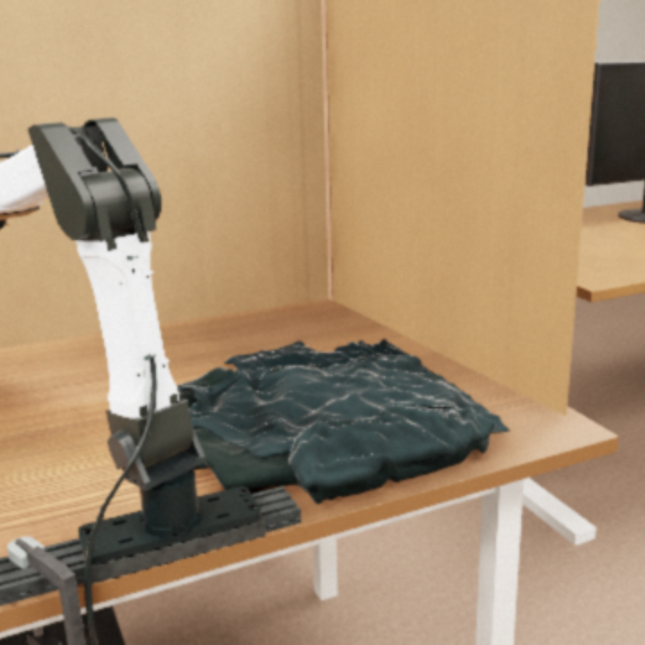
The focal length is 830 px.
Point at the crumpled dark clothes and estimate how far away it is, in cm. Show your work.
Location: (348, 450)
Opposite edges: (211, 471), (488, 438)
Span in the image = sqrt((488 - 211)^2 + (471 - 438)^2) = 279 px
True span: about 37.8 cm
Depth = focal length * true span / span in the image = 830 * 37.8 / 279 = 112.5 cm
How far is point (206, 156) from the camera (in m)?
1.635
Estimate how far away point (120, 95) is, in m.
1.529
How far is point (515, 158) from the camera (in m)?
1.275
